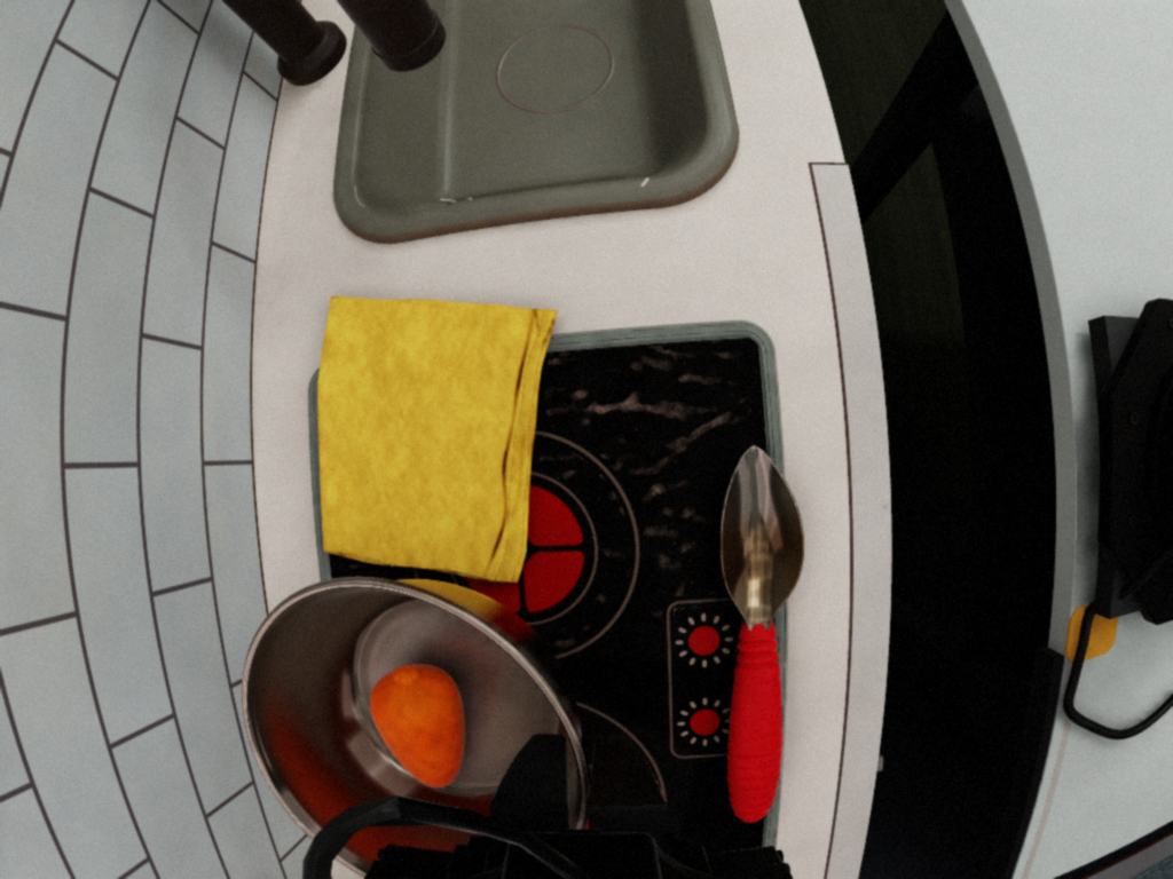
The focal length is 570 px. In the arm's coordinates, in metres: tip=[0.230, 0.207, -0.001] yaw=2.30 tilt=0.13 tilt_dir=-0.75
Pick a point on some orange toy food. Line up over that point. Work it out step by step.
Orange toy food: pixel (404, 702)
Going straight down, the gripper lands at: (603, 682)
Offset right in the picture ≈ -0.057 m
Offset up in the picture ≈ 0.013 m (as if seen from straight overhead; perspective puts the point's pixel below the landing spot)
Picture right, in the arm's axes = (cos(yaw), sin(yaw)) = (cos(2.30), sin(2.30)) = (-0.666, 0.746)
Picture up, in the arm's axes = (-sin(yaw), cos(yaw)) = (-0.746, -0.666)
Move = offset right × picture right + offset up × picture up = -0.057 × (-0.666, 0.746) + 0.013 × (-0.746, -0.666) = (0.028, -0.051) m
New position = tip + move = (0.230, 0.207) + (0.028, -0.051) = (0.258, 0.156) m
Distance to move = √(0.028² + (-0.051)²) = 0.058 m
Already lined up (within 0.02 m)? 0.058 ≥ 0.02, so no
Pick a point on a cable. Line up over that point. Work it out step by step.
Cable: pixel (1067, 699)
Going straight down, the gripper lands at: (603, 682)
Offset right in the picture ≈ 0.225 m
Offset up in the picture ≈ -0.028 m
Picture right, in the arm's axes = (cos(yaw), sin(yaw)) = (cos(2.30), sin(2.30)) = (-0.666, 0.746)
Picture up, in the arm's axes = (-sin(yaw), cos(yaw)) = (-0.746, -0.666)
Move = offset right × picture right + offset up × picture up = 0.225 × (-0.666, 0.746) + (-0.028) × (-0.746, -0.666) = (-0.129, 0.186) m
New position = tip + move = (0.230, 0.207) + (-0.129, 0.186) = (0.101, 0.393) m
Distance to move = √((-0.129)² + 0.186²) = 0.226 m
Already lined up (within 0.02 m)? 0.226 ≥ 0.02, so no
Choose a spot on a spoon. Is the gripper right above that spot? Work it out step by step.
Spoon: pixel (760, 539)
Going straight down, the gripper lands at: (603, 682)
Offset right in the picture ≈ 0.060 m
Offset up in the picture ≈ 0.059 m
Picture right, in the arm's axes = (cos(yaw), sin(yaw)) = (cos(2.30), sin(2.30)) = (-0.666, 0.746)
Picture up, in the arm's axes = (-sin(yaw), cos(yaw)) = (-0.746, -0.666)
Move = offset right × picture right + offset up × picture up = 0.060 × (-0.666, 0.746) + 0.059 × (-0.746, -0.666) = (-0.084, 0.005) m
New position = tip + move = (0.230, 0.207) + (-0.084, 0.005) = (0.146, 0.212) m
Distance to move = √((-0.084)² + 0.005²) = 0.084 m
Lined up (within 0.02 m)? 0.084 ≥ 0.02, so no
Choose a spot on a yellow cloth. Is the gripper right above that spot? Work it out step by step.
Yellow cloth: pixel (446, 469)
Going straight down, the gripper lands at: (603, 682)
Offset right in the picture ≈ -0.061 m
Offset up in the picture ≈ 0.087 m
Picture right, in the arm's axes = (cos(yaw), sin(yaw)) = (cos(2.30), sin(2.30)) = (-0.666, 0.746)
Picture up, in the arm's axes = (-sin(yaw), cos(yaw)) = (-0.746, -0.666)
Move = offset right × picture right + offset up × picture up = -0.061 × (-0.666, 0.746) + 0.087 × (-0.746, -0.666) = (-0.024, -0.103) m
New position = tip + move = (0.230, 0.207) + (-0.024, -0.103) = (0.206, 0.104) m
Distance to move = √((-0.024)² + (-0.103)²) = 0.106 m
Lined up (within 0.02 m)? 0.106 ≥ 0.02, so no
